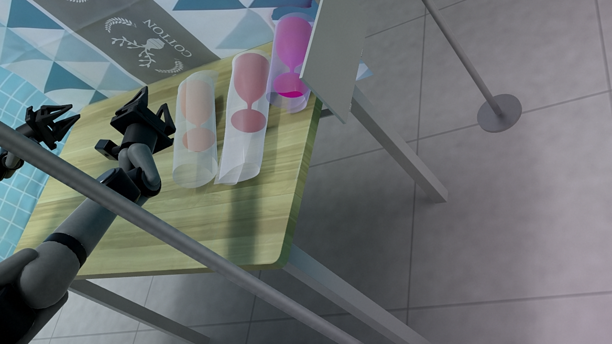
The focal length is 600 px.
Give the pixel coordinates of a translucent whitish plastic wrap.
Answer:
(237, 167)

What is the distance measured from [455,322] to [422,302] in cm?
12.1

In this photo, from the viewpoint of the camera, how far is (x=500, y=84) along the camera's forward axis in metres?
1.942

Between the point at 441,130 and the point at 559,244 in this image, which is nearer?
the point at 559,244

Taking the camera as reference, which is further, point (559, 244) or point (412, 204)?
point (412, 204)

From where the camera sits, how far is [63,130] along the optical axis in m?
1.448

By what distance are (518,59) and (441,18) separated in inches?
19.80

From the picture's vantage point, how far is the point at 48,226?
5.426 ft

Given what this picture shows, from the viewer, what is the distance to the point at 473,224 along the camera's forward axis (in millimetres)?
1735

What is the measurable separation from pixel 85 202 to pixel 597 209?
126.0 cm

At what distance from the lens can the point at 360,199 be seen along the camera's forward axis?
6.701 ft

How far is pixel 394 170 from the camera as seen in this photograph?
2.020 m

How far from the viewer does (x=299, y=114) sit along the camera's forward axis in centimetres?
124.7

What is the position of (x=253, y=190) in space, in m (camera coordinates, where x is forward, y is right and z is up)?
(1.209, -0.107, -0.037)

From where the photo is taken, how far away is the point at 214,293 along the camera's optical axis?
7.318 ft

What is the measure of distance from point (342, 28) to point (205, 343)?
4.272 feet

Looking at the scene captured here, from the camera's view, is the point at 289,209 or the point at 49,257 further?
the point at 289,209

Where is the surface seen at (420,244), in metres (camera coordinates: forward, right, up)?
(1.806, 0.347, -0.221)
